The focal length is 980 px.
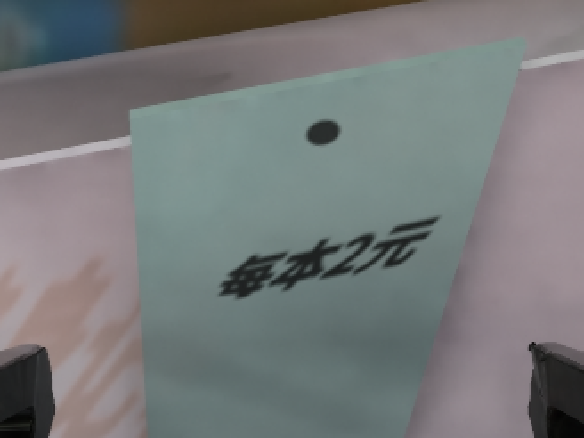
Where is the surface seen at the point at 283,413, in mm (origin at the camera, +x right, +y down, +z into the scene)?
(-2, 44, 221)

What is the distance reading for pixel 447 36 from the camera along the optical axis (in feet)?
0.583

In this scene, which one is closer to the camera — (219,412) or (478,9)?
(478,9)

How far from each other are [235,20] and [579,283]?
104 millimetres

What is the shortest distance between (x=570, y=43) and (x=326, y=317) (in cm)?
7.1

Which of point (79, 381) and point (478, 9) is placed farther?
point (79, 381)

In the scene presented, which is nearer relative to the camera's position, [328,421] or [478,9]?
[478,9]

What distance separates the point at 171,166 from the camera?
15.5 cm

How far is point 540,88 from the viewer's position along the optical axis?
0.214 metres

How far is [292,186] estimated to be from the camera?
0.539 feet

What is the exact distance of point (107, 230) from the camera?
0.220 metres

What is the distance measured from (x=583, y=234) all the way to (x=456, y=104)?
87 mm

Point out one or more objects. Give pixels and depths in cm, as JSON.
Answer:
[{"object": "price card", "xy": [316, 307], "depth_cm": 19.2}]

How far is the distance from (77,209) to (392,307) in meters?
0.073

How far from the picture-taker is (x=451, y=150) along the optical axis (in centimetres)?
16.6

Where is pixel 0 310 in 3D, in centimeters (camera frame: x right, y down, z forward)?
(-6.7, 2.1, 22.6)

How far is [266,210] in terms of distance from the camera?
0.551ft

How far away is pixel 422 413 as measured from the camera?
247 millimetres
